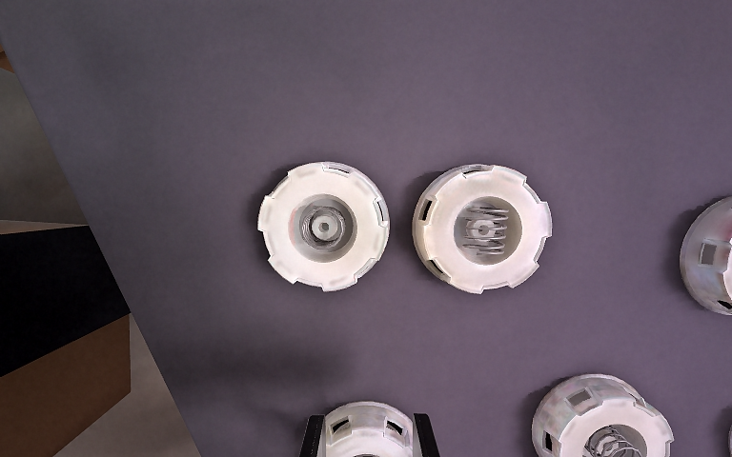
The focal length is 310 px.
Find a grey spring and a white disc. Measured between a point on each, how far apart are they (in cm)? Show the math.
Grey spring: at (623, 447), depth ≈ 15.1 cm
White disc: at (354, 188), depth ≈ 14.6 cm
Difference across the image ≈ 18.1 cm
Depth difference = 15.1 − 14.6 = 0.5 cm
Straight-line distance = √(difference across the image² + depth difference²) = √(18.1² + 0.5²) = 18.1 cm
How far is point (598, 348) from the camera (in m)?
0.17
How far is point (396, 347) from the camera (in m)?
0.17
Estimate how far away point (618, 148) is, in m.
0.16
